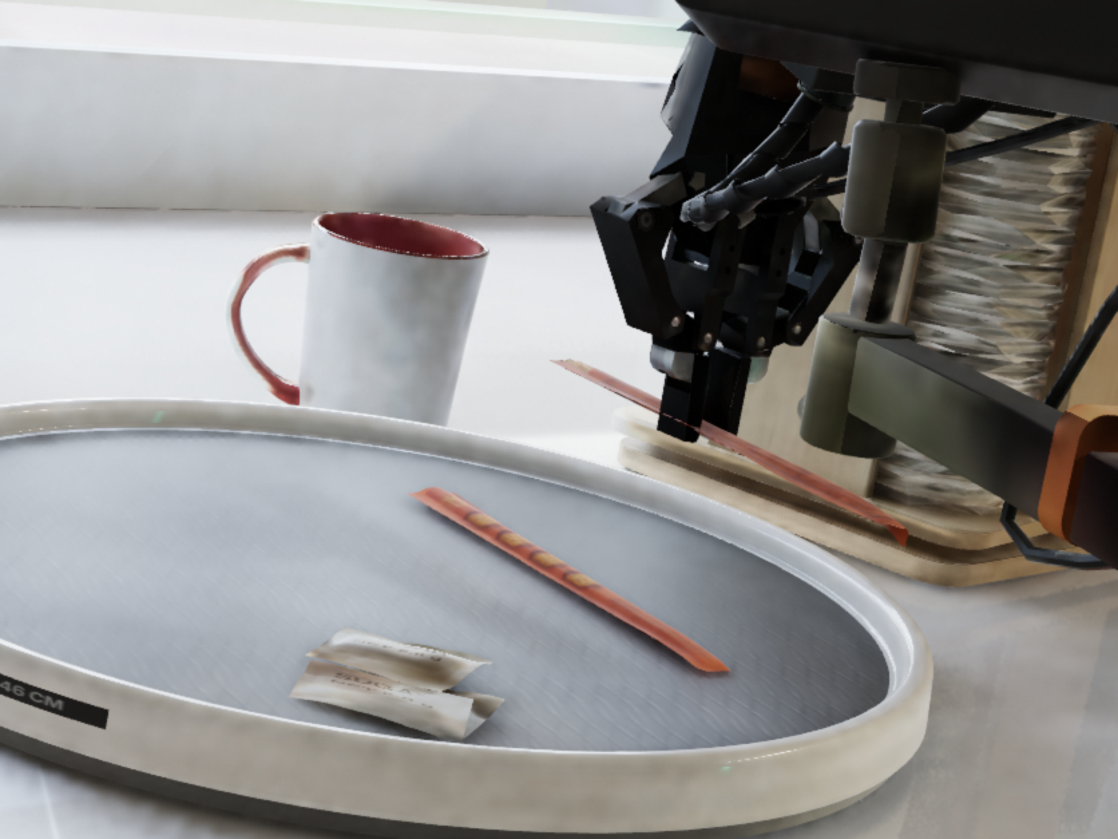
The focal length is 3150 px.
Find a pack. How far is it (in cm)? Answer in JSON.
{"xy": [805, 479], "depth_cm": 124.9}
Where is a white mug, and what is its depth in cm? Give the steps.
Location: (388, 321)
Edge pixels: (227, 294), (469, 328)
Apparent size = sqrt((469 - 227)^2 + (328 - 294)^2) = 244 px
Actual size: about 11.9 cm
Distance = focal length * actual size / apparent size = 3150 * 11.9 / 244 = 153.6 cm
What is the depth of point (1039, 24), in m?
0.957
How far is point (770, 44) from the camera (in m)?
1.017
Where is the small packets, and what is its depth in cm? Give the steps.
Location: (412, 661)
Edge pixels: (322, 644), (467, 675)
Apparent size = sqrt((467 - 322)^2 + (675 - 644)^2) = 148 px
Actual size: about 5.8 cm
Distance = focal length * actual size / apparent size = 3150 * 5.8 / 148 = 123.4 cm
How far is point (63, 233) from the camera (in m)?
1.940
